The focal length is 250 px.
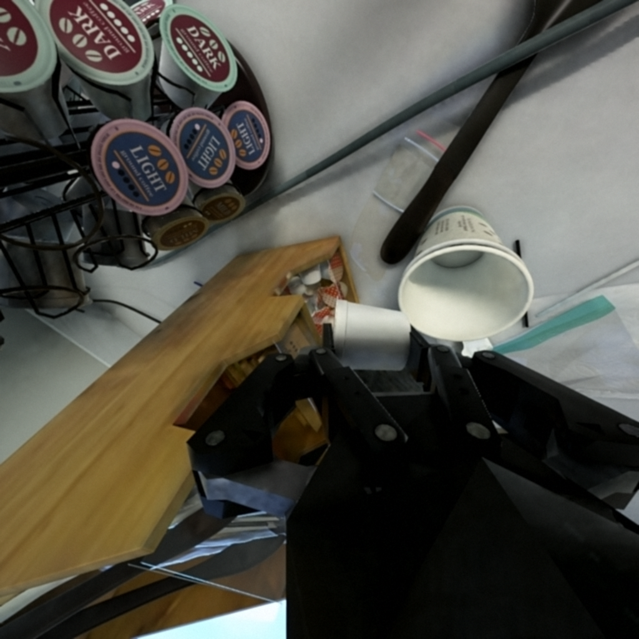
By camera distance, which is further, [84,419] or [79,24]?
[84,419]

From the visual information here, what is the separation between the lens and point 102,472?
15.1 cm

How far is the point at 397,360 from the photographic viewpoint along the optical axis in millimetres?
150

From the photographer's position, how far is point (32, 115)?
0.125 m

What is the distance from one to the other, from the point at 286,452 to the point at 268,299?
0.180 meters

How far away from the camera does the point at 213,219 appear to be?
0.262 m

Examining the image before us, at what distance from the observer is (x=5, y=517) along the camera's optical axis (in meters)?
0.149

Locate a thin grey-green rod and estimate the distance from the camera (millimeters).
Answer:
(551, 38), 160 millimeters

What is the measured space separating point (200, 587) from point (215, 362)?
20.7 centimetres

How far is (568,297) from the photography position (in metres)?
0.280

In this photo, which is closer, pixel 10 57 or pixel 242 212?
pixel 10 57

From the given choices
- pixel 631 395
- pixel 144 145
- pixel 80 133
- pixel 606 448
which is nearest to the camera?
pixel 606 448

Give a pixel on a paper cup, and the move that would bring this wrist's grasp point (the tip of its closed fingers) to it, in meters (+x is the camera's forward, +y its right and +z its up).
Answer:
[480,309], offset (0.056, 0.113, 0.019)

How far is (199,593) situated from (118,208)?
0.352 m

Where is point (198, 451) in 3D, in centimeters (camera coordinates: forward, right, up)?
(7.0, -3.3, -3.6)

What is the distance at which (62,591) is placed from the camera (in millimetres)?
211

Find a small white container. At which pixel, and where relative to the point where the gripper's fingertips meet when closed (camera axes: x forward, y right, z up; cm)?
[359, 324], offset (-2.3, -0.6, 0.7)

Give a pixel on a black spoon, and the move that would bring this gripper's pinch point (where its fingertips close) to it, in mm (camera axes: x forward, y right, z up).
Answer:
(488, 106), offset (19, 96, 169)

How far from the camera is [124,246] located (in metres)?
0.211

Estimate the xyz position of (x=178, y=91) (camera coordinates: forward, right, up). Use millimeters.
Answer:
(201, -111, 181)

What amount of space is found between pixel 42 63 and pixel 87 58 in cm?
3.7
